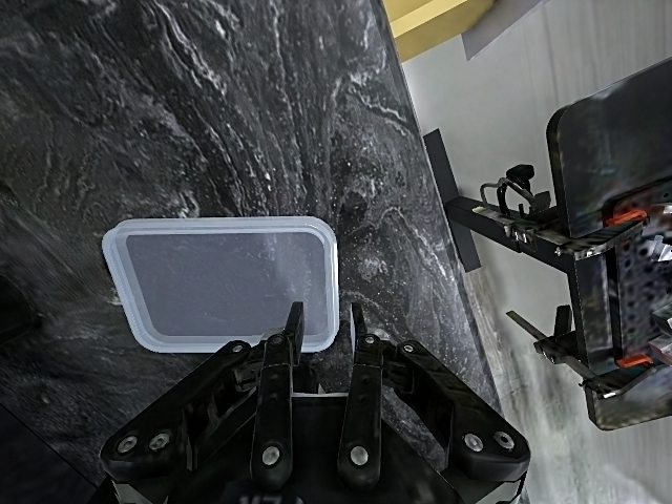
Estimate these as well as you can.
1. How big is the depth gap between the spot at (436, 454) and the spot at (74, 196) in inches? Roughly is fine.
4 in
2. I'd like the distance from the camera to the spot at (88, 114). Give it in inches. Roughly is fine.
8 in
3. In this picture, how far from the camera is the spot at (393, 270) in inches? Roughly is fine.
10 in
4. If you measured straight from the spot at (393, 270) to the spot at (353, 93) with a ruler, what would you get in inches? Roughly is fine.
6 in
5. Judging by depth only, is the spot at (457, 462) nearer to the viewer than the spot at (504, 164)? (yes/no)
yes
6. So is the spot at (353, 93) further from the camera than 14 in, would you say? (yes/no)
no
